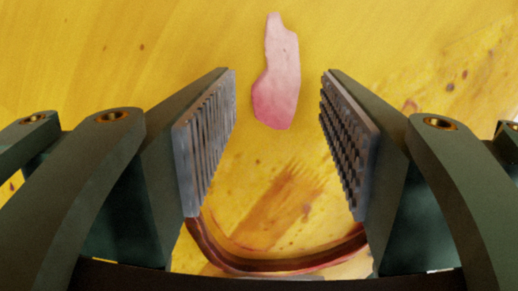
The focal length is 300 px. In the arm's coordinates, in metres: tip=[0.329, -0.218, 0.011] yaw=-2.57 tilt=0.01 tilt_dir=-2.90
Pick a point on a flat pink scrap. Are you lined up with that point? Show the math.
Flat pink scrap: at (283, 62)
Going straight down, the gripper lands at: (277, 82)
Gap right in the picture ≈ 0.002 m
Gap up in the picture ≈ 0.011 m
Picture right, in the arm's axes = (cos(yaw), sin(yaw)) = (cos(-2.57), sin(-2.57)) = (-0.841, -0.541)
Picture up, in the arm's axes = (-sin(yaw), cos(yaw)) = (0.541, -0.841)
Move = gap right * picture right + gap up * picture up = 0.002 * (-0.841, -0.541) + 0.011 * (0.541, -0.841) = (0.004, -0.010) m
Target = tip + move = (0.329, -0.218) + (0.004, -0.010) = (0.333, -0.228) m
Length of the move = sqrt(0.004^2 + (-0.010)^2) = 0.011 m
Lined up (within 0.02 m)? 0.011 < 0.02, so yes
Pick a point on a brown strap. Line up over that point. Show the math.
Brown strap: at (285, 270)
Going straight down, the gripper lands at: (277, 82)
Gap right in the picture ≈ 0.008 m
Gap up in the picture ≈ -0.122 m
Picture right, in the arm's axes = (cos(yaw), sin(yaw)) = (cos(-2.57), sin(-2.57)) = (-0.841, -0.541)
Picture up, in the arm's axes = (-sin(yaw), cos(yaw)) = (0.541, -0.841)
Move = gap right * picture right + gap up * picture up = 0.008 * (-0.841, -0.541) + (-0.122) * (0.541, -0.841) = (-0.073, 0.098) m
Target = tip + move = (0.329, -0.218) + (-0.073, 0.098) = (0.256, -0.120) m
Length of the move = sqrt((-0.073)^2 + 0.098^2) = 0.122 m
Lined up to begin with (within 0.02 m)? 0.122 >= 0.02, so no
